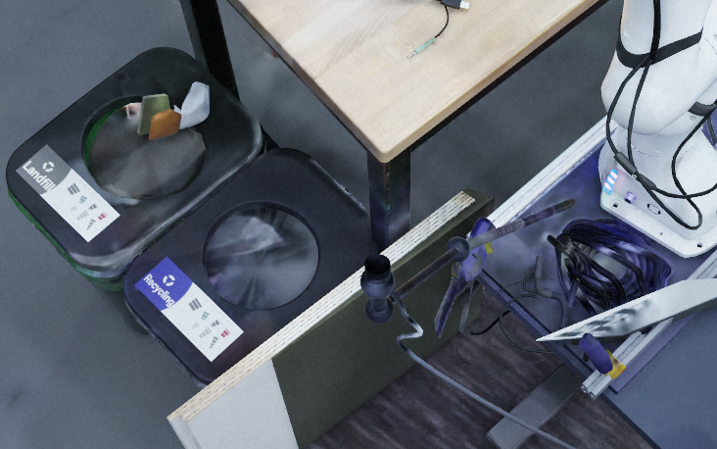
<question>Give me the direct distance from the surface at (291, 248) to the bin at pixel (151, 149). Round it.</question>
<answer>Approximately 0.3 m.</answer>
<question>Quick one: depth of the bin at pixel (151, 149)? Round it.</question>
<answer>It's roughly 2.4 m from the lens.</answer>
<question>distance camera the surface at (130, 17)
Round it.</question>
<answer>Somewhere near 3.2 m.</answer>
